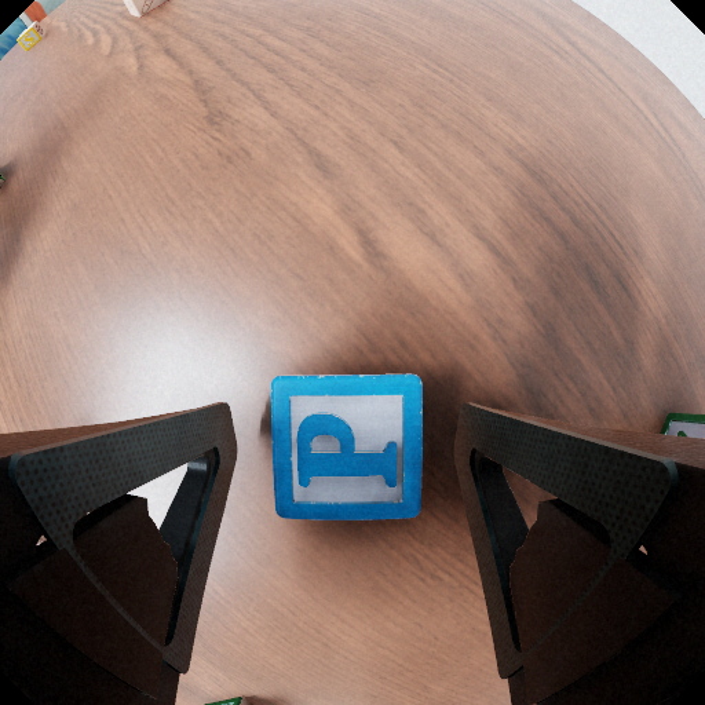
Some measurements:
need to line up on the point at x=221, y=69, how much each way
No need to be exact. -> 2 inches to the left and 6 inches up
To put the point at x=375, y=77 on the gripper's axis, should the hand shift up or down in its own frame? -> up
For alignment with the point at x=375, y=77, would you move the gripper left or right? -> right
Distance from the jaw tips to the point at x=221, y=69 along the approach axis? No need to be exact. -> about 3 inches
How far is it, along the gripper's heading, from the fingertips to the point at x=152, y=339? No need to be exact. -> about 1 inch
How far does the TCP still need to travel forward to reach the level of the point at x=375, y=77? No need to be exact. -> about 3 inches
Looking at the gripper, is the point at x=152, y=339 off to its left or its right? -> left
